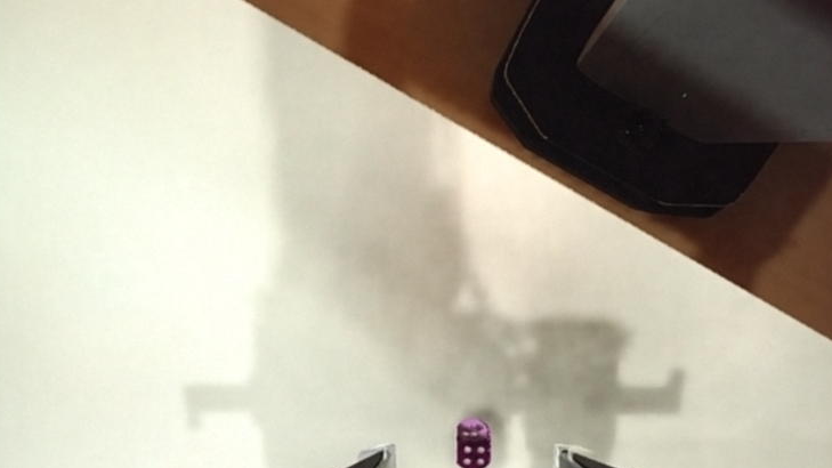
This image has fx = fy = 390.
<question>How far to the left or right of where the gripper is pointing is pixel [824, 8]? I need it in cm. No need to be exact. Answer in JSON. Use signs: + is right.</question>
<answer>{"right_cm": 30}</answer>
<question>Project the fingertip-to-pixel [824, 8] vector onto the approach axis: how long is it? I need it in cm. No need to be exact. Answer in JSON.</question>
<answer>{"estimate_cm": 21}</answer>
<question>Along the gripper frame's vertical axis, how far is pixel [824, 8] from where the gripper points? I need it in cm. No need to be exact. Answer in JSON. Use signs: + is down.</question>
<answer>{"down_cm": -25}</answer>
